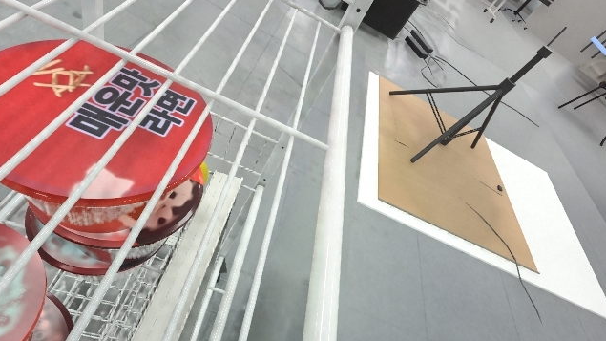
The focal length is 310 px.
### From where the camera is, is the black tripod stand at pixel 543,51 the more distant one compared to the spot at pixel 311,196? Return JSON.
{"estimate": true}

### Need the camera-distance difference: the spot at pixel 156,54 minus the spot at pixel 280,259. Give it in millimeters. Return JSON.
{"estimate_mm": 283}

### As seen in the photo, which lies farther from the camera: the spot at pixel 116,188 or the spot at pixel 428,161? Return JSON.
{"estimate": "spot at pixel 428,161"}

